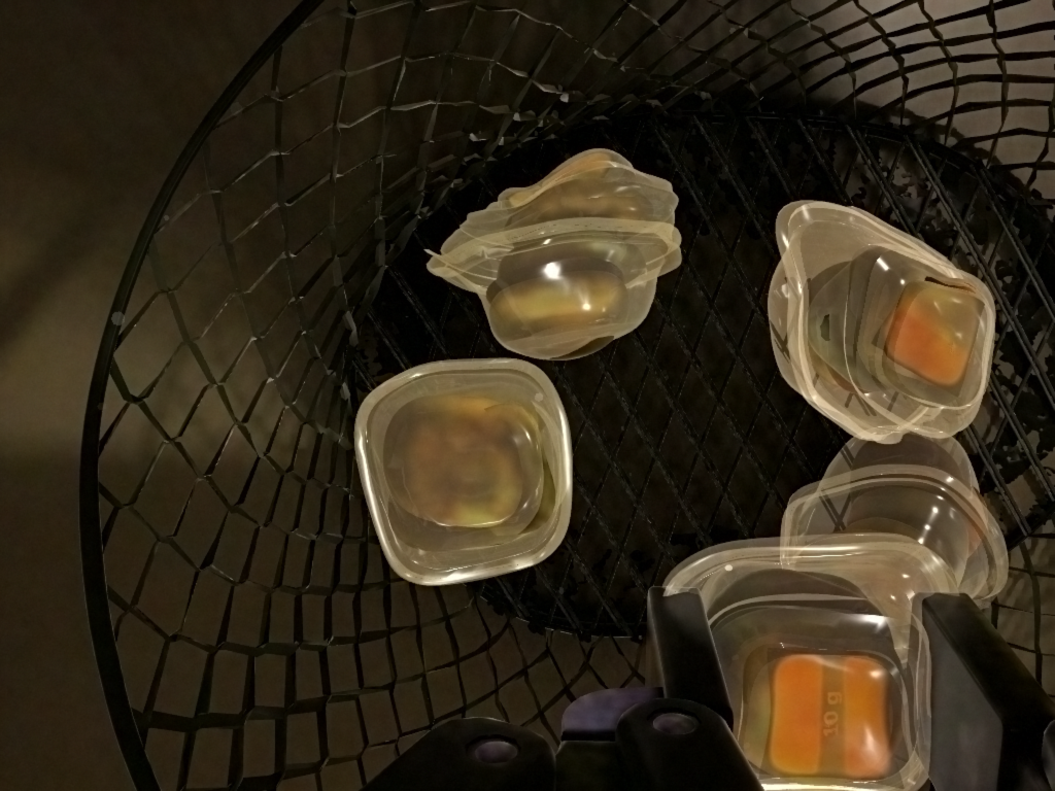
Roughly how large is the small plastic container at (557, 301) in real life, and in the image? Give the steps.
Actual size ≈ 4.1 cm
Edge pixels: (486, 314), (673, 191)
Size in pixels = √((673 - 486)² + (314 - 191)²) = 224 px
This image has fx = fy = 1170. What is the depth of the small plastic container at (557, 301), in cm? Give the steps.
Distance from the camera = focal length × actual size / size in pixels = 1170 × 4.1 / 224 = 21.4 cm
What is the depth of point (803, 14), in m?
0.185
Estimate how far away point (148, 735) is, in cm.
26.8
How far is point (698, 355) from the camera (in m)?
0.247
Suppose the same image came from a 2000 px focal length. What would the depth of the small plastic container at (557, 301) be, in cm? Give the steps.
Distance from the camera = focal length × actual size / size in pixels = 2000 × 4.1 / 224 = 36.6 cm
